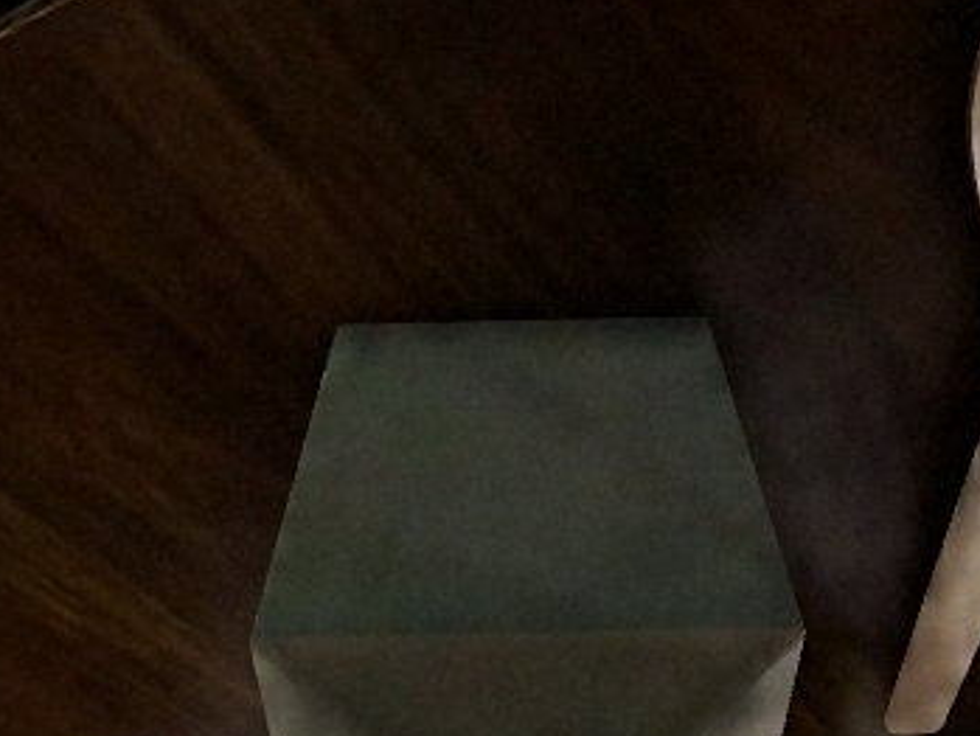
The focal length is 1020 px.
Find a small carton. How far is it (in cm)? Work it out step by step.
Location: (433, 585)
Edges: (258, 677), (797, 664)
Apparent size = √((797 - 258)² + (677 - 664)²) = 539 px
Physical size ≈ 4.8 cm
Distance from the camera = focal length · physical size / apparent size = 1020 · 4.8 / 539 = 9.1 cm
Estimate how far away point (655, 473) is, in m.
0.11
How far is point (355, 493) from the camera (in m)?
0.11
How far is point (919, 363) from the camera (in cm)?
14.2
